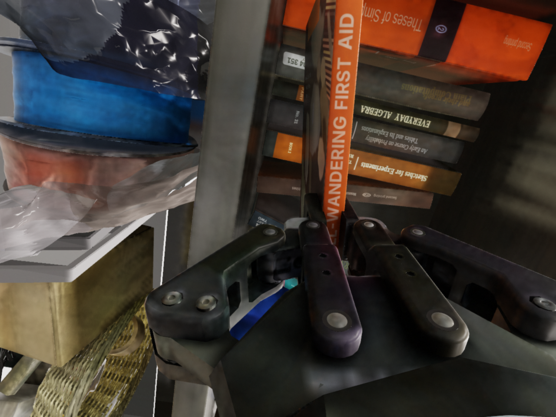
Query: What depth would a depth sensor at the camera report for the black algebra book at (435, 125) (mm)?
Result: That's 336 millimeters.
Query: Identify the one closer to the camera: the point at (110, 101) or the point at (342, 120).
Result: The point at (342, 120) is in front.
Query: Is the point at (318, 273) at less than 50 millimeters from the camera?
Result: nope
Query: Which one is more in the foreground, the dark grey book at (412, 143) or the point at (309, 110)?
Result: The point at (309, 110) is closer.
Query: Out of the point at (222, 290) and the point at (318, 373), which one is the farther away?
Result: It would be the point at (222, 290).
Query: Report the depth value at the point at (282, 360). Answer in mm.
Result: About 68 millimeters.
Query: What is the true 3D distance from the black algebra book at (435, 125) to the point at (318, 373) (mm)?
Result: The distance is about 344 millimeters.
